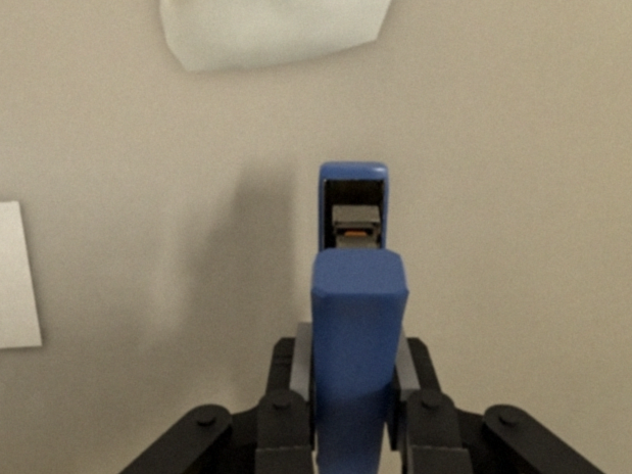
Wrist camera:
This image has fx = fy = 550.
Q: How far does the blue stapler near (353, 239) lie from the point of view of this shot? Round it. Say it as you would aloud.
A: Fourteen centimetres
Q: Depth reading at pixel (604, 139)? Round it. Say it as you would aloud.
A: Twenty-one centimetres
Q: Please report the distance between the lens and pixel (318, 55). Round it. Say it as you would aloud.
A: Twenty centimetres
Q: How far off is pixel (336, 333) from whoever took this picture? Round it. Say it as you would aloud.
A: Thirteen centimetres
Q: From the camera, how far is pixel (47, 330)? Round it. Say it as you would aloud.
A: Twenty-five centimetres
